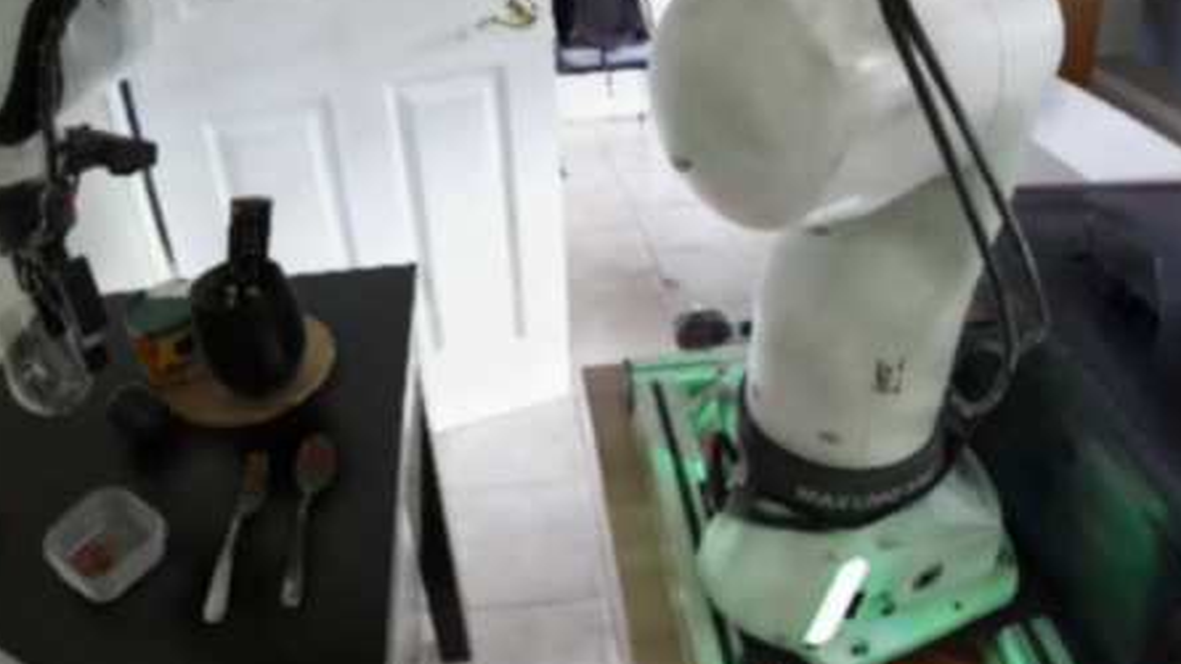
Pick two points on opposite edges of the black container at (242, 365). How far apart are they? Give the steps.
Physical span ≈ 9.9 cm
Edge pixels: (196, 342), (303, 316)
Apparent span = √((303 - 196)² + (342 - 316)²) = 110 px
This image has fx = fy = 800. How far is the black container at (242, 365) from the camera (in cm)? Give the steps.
Depth = focal length × physical span / apparent span = 800 × 9.9 / 110 = 72.0 cm
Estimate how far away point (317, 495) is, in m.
0.620
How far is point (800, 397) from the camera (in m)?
0.364
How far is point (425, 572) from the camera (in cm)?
113.0
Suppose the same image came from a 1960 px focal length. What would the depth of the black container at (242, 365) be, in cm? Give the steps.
Depth = focal length × physical span / apparent span = 1960 × 9.9 / 110 = 176.4 cm
